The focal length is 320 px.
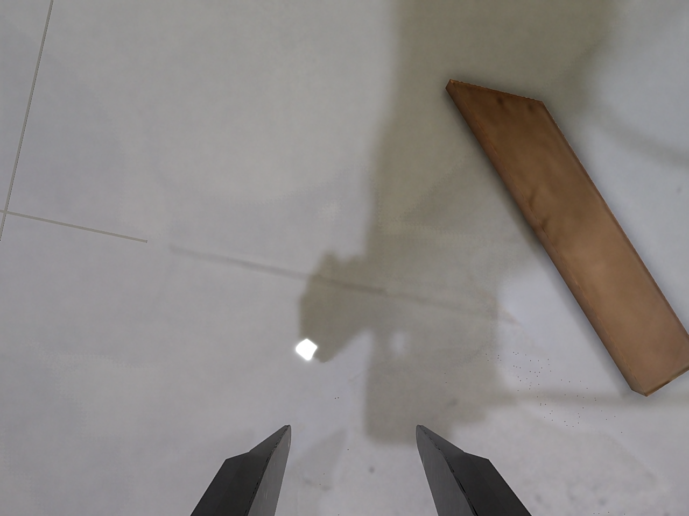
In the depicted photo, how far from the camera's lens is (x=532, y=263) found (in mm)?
171

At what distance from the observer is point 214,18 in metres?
0.18

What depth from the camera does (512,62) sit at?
173 millimetres

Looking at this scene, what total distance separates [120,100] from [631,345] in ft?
0.97

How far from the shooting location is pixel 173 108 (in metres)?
0.18

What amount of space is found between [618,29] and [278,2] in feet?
0.60

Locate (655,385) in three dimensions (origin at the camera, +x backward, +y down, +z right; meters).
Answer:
(-0.159, 0.063, 0.153)

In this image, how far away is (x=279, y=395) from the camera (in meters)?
0.17

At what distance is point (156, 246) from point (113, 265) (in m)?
0.03

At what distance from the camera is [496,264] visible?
6.74 inches

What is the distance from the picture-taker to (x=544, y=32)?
0.568 feet

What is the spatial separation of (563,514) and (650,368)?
0.09m

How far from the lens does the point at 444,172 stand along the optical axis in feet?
0.57

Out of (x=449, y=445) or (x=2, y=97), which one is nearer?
(x=449, y=445)

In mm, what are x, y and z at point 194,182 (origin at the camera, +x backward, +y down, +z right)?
(-176, -41, -81)

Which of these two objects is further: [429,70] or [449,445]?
[429,70]
